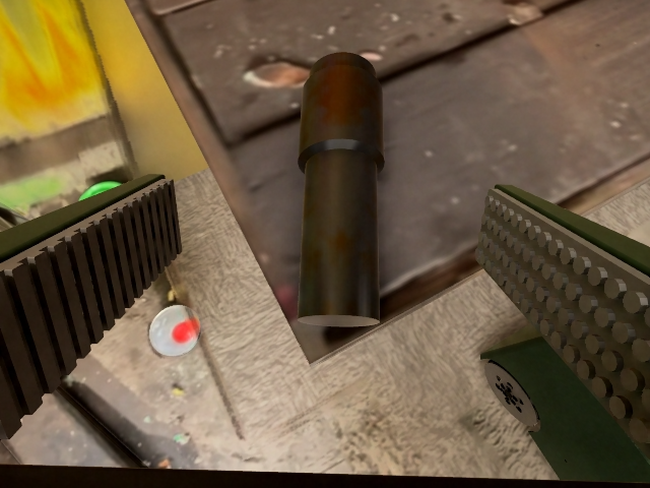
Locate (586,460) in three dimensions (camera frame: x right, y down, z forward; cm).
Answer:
(39.2, 32.3, 56.5)

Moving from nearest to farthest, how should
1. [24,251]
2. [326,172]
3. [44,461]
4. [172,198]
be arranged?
[24,251] → [172,198] → [326,172] → [44,461]

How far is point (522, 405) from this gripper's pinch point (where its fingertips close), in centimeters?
72.1

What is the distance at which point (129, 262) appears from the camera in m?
0.083

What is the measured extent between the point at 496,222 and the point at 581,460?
2.231 ft

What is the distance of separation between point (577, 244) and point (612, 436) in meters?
0.586

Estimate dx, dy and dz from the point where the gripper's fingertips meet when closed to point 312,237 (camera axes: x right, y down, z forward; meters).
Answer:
(-0.005, 0.010, 0.005)

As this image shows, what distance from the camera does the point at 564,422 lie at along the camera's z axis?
0.574 meters

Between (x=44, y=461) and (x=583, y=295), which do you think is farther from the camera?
(x=44, y=461)

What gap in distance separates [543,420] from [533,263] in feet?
2.288

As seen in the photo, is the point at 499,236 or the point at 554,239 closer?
the point at 554,239

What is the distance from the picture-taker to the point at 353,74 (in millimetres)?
142

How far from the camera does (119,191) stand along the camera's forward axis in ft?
0.284

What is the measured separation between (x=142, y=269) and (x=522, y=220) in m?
0.088

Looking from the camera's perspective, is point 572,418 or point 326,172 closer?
point 326,172

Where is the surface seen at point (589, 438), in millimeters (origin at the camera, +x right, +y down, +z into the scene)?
(375, 276, 534)

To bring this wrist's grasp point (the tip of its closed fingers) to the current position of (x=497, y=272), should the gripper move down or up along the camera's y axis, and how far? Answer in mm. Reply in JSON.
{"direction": "down", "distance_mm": 20}

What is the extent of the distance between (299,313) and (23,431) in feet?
2.922

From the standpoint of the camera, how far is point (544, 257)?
0.077 m

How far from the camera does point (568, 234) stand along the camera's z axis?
7.1 cm

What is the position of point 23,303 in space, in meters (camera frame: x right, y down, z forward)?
(-0.043, 0.008, 0.053)

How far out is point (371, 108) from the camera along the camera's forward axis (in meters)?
0.141

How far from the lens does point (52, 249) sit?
0.194 feet

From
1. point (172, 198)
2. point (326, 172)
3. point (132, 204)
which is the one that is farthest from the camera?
point (326, 172)

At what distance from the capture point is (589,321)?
0.209 ft

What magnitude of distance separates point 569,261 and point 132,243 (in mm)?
88

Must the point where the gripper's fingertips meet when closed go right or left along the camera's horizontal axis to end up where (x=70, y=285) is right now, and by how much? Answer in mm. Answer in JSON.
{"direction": "left", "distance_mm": 44}
